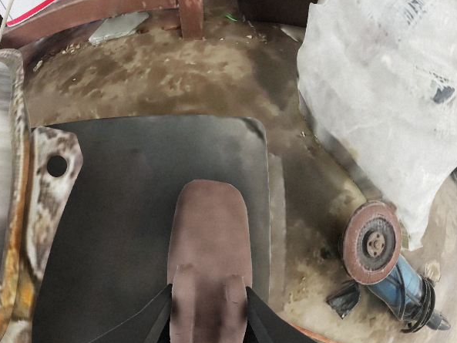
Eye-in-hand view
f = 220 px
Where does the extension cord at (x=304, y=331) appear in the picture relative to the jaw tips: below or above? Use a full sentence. The extension cord at (x=304, y=331) appears below the jaw tips in the picture.
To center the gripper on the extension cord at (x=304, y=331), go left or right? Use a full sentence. With respect to the fingers, the extension cord at (x=304, y=331) is located on the right.
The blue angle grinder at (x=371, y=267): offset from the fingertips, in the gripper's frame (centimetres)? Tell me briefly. Move 20.3 centimetres right, 7.8 centimetres down and 10.0 centimetres forward.
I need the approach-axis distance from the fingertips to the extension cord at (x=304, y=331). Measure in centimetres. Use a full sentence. Looking down the gripper's axis, the fingertips are behind the extension cord at (x=304, y=331) by 12.0 centimetres.
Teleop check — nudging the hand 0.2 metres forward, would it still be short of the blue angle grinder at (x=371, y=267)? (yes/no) No
